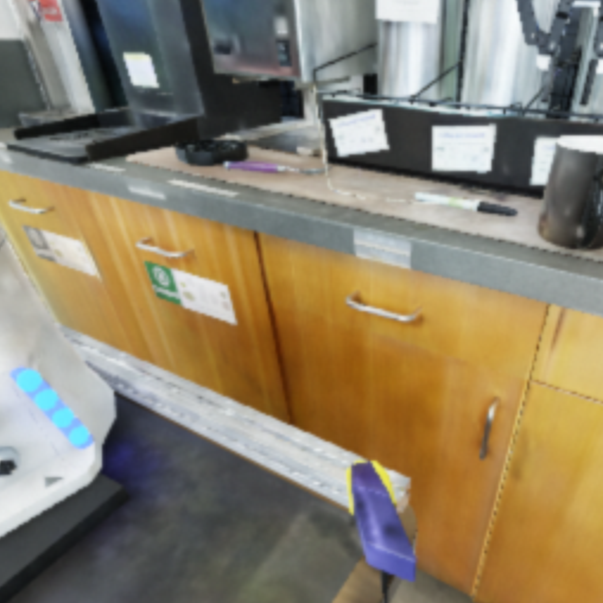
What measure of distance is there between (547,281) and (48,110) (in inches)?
46.10

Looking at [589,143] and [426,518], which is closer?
[589,143]

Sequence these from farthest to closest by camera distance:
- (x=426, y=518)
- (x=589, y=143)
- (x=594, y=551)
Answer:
(x=426, y=518)
(x=594, y=551)
(x=589, y=143)

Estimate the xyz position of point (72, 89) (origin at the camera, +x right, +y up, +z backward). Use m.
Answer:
(-0.460, 0.452, -1.206)

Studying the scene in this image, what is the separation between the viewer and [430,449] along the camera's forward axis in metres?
0.646

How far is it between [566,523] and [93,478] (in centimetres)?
59.0

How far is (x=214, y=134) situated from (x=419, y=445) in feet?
2.470

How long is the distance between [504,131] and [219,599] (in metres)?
0.600

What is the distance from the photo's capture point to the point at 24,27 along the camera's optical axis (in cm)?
114.9

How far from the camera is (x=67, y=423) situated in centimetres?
32.5

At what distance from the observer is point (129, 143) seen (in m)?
0.894

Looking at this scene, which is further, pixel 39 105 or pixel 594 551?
pixel 39 105

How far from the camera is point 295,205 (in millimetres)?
611

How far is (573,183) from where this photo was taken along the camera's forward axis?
38.9 cm

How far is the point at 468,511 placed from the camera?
2.138 feet

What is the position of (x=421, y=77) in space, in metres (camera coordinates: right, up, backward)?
(0.225, 0.373, -0.762)

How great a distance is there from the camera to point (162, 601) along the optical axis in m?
0.251
